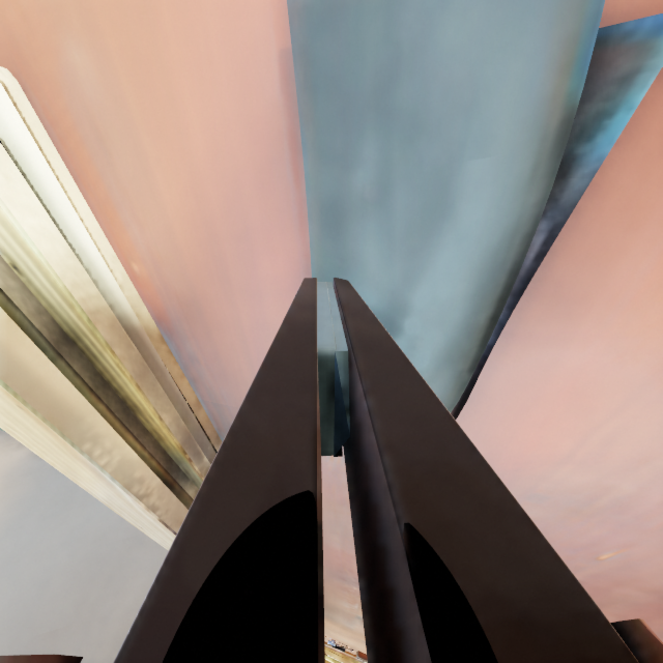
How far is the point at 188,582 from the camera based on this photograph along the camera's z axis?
1.1 centimetres

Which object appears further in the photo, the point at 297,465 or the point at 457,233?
the point at 457,233

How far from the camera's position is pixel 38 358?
0.223 ft

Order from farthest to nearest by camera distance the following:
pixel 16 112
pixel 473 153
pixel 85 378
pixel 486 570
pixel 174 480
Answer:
pixel 174 480 → pixel 85 378 → pixel 16 112 → pixel 473 153 → pixel 486 570

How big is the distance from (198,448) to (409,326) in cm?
14.7

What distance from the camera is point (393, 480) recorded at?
0.048ft

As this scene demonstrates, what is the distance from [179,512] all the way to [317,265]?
16.7 cm

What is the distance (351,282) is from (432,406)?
0.152ft

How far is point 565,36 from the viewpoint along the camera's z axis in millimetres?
27

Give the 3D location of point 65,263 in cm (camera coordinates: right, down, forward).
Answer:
(-8.8, -2.2, 6.8)

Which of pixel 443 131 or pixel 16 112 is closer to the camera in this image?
pixel 443 131

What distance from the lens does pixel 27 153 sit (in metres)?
0.06

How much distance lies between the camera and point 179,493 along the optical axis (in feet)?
0.44

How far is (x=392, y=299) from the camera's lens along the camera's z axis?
0.179 feet

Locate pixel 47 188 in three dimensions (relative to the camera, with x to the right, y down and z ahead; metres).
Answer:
(-0.093, -0.047, 0.067)

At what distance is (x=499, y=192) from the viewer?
0.04 meters

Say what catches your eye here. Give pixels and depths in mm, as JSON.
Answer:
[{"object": "wooden plank", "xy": [32, 225], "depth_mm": 61}]
